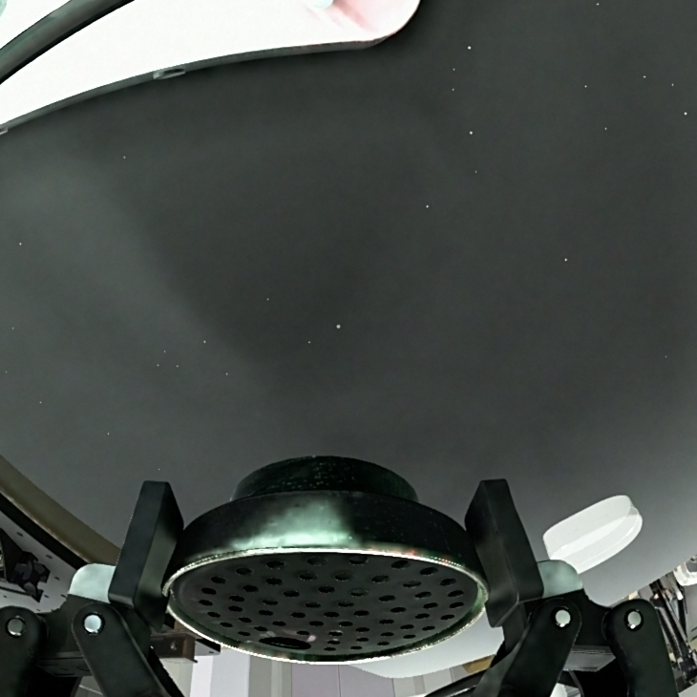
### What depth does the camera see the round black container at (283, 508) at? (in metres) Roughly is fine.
0.09

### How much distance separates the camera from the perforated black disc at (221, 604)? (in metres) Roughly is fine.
0.10

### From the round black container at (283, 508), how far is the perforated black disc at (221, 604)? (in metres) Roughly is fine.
0.04

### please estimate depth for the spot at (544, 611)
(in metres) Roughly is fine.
0.07

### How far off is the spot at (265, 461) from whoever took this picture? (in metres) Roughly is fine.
0.20

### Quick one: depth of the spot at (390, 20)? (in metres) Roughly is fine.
0.09

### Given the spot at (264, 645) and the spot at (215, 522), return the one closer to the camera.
spot at (215, 522)

